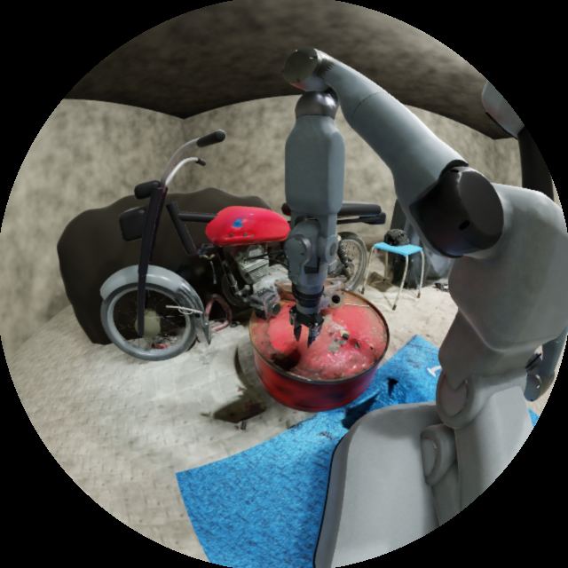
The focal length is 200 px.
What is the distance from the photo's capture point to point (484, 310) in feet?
0.566

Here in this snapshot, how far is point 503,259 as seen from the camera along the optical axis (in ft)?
0.445

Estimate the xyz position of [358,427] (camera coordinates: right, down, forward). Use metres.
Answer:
(0.184, 0.355, 0.379)

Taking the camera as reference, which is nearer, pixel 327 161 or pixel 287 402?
pixel 327 161

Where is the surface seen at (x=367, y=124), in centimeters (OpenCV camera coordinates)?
(10.9, -20.8, 18.4)

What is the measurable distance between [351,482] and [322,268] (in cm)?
48.0

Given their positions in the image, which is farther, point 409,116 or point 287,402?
point 287,402

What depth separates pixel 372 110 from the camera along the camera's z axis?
6.56 inches

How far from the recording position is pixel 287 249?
36.8cm

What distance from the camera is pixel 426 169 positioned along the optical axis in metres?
0.151

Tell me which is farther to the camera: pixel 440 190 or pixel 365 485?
pixel 365 485

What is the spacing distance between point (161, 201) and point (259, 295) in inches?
23.03

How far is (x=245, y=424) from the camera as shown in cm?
62.5

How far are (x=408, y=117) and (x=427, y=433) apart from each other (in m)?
0.583

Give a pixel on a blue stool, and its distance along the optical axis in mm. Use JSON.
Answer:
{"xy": [383, 246], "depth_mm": 1282}

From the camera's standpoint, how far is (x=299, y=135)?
27.1 centimetres

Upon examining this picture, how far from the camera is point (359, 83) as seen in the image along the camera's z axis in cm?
16.0

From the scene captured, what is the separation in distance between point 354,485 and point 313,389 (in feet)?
1.134
